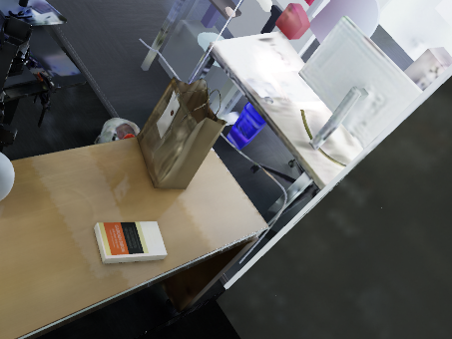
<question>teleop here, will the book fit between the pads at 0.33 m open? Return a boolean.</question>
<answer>true</answer>
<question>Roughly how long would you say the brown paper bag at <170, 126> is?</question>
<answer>0.4 m</answer>
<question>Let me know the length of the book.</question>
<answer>0.2 m</answer>
